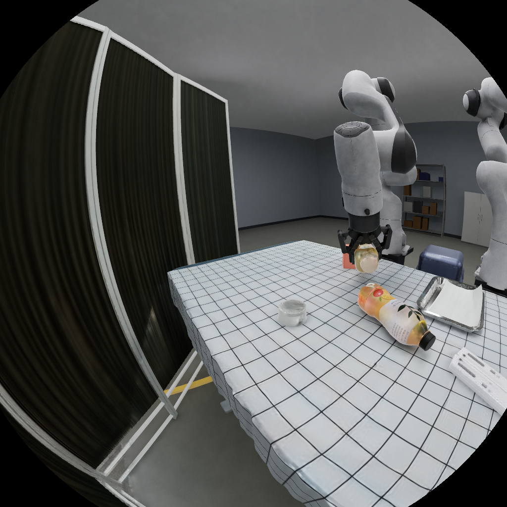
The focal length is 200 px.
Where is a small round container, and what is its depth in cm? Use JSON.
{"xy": [287, 322], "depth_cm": 39.0}
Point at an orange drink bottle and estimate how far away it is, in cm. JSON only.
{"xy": [403, 317], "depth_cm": 27.2}
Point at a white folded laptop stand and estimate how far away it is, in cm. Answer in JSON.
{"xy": [459, 359], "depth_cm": 17.7}
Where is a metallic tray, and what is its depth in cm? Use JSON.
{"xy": [422, 304], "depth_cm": 35.6}
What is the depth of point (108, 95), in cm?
42.9
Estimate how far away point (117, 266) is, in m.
0.584
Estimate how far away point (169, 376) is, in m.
0.798
